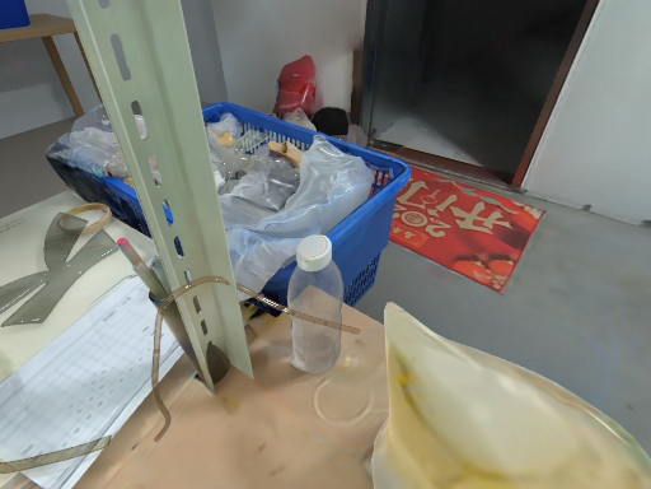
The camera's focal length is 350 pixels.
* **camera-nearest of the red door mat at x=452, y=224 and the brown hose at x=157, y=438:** The brown hose.
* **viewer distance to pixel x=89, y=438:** 36.2 cm.
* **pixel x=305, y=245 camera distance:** 33.7 cm.
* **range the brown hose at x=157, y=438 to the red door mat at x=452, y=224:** 180.2 cm.
